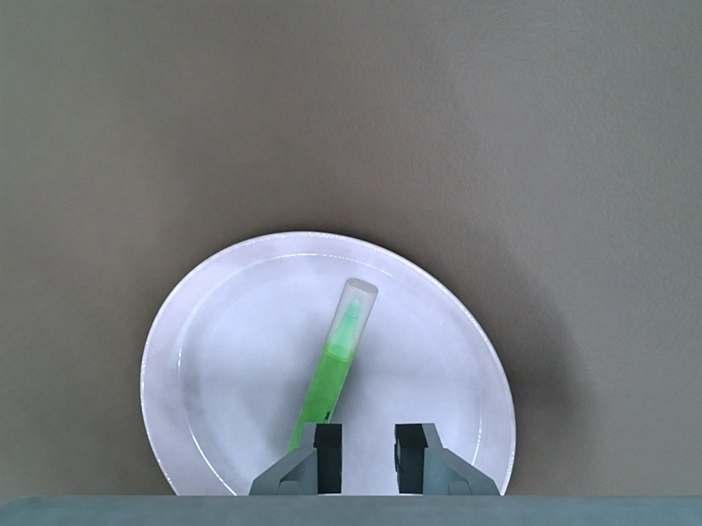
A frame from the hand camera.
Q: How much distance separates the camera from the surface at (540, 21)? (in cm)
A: 16.5
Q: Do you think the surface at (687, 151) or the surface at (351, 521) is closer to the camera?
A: surface at (351, 521)
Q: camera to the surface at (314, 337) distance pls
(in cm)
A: 20.8
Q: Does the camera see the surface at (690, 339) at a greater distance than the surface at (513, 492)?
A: no
